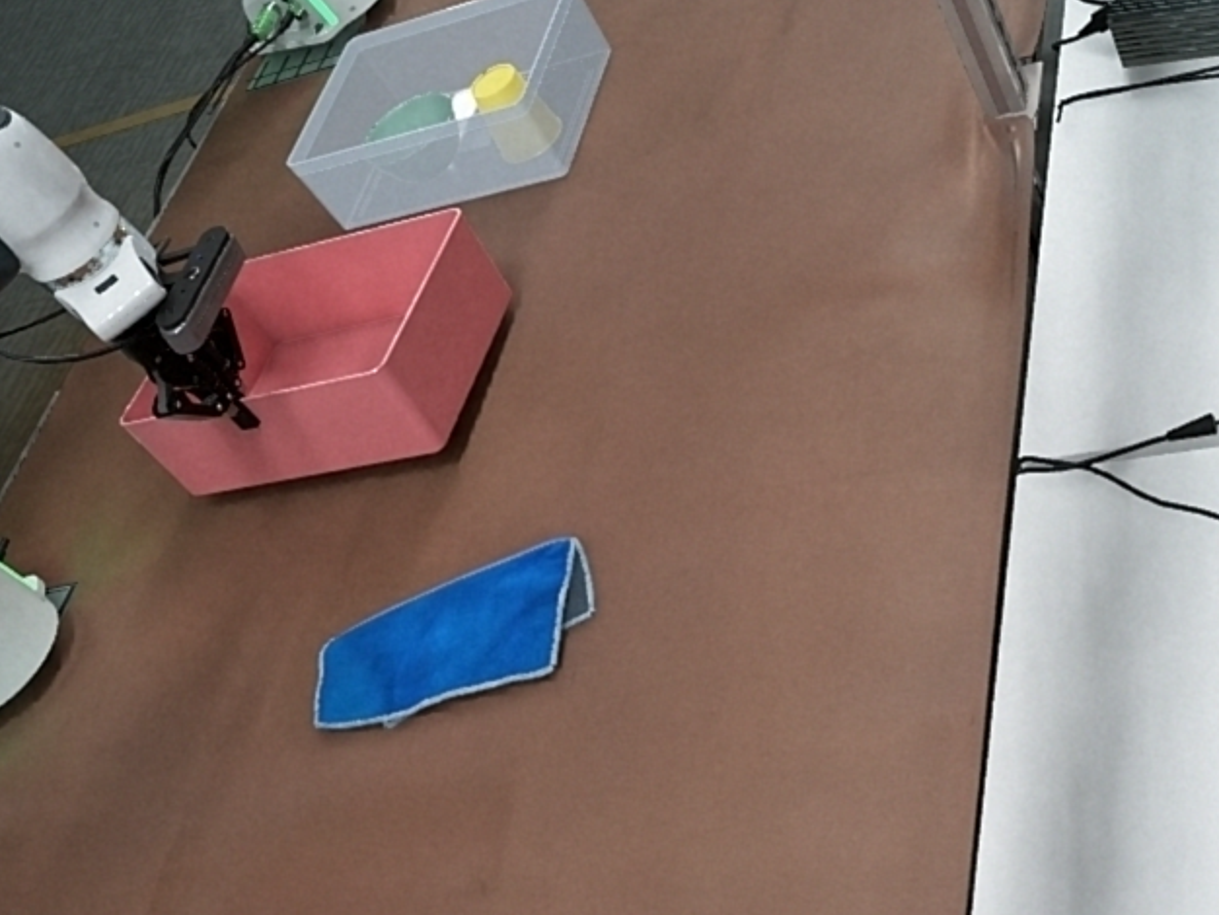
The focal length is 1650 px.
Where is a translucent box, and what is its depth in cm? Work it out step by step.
Position in the image: (540, 117)
Opposite edges: (288, 158), (607, 61)
Span in pixels = sqrt((607 - 288)**2 + (158 - 61)**2) = 333 px
Physical span ~ 37.6 cm
Distance from the camera = focal length * physical span / span in pixels = 1650 * 37.6 / 333 = 186.3 cm
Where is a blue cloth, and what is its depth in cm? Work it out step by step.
Position in the image: (369, 686)
Opposite edges: (315, 700), (593, 589)
Span in pixels = sqrt((593 - 315)**2 + (700 - 589)**2) = 299 px
Physical span ~ 26.2 cm
Distance from the camera = focal length * physical span / span in pixels = 1650 * 26.2 / 299 = 144.6 cm
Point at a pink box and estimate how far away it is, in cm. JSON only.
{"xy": [376, 392], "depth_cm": 147.2}
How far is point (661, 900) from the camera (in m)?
1.153
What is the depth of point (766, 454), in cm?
139.3
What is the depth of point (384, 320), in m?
1.731
